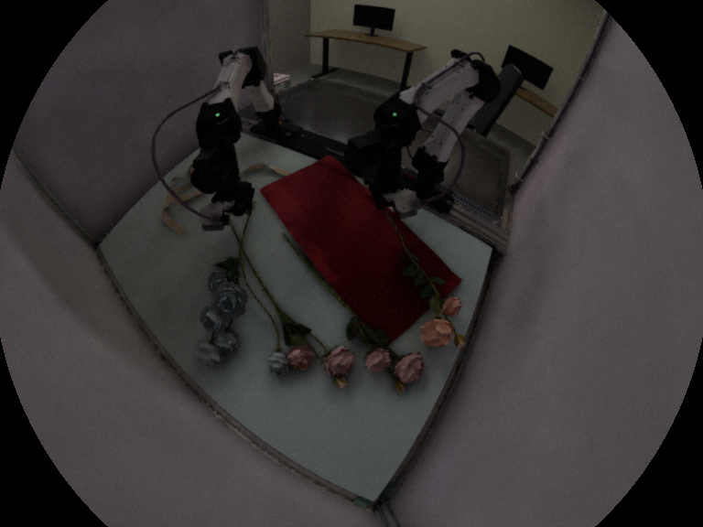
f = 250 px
[request] What depth does the camera see the orange flower at column 435, row 334 at?
[reply] 16.9 in
[request] What depth does the camera see the grey-blue flower at column 220, row 309 at?
[reply] 16.6 in
[request] What depth does the camera see the pink flower at column 341, row 359 at?
[reply] 16.9 in
